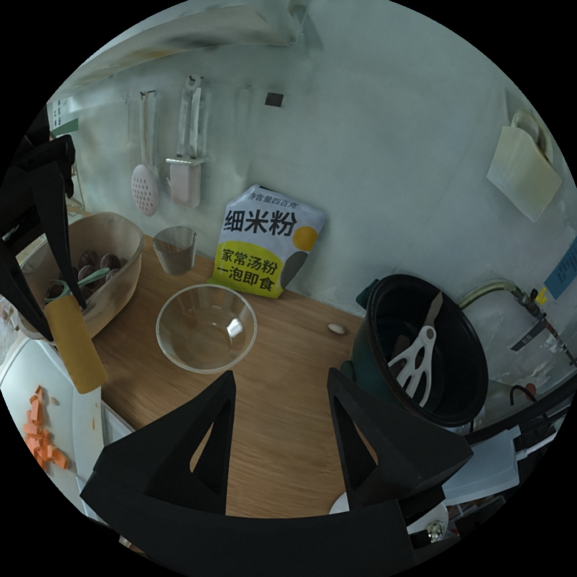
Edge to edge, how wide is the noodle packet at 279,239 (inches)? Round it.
Approximately 5 in.
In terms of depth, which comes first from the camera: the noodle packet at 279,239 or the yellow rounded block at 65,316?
The yellow rounded block, I think.
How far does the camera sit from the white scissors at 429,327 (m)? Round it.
The white scissors at 429,327 sits about 0.24 m away.
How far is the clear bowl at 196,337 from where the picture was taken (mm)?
Its depth is about 269 mm.
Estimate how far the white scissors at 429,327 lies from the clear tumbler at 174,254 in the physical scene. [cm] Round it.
~39 cm
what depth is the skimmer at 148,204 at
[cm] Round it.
About 29 cm from the camera.
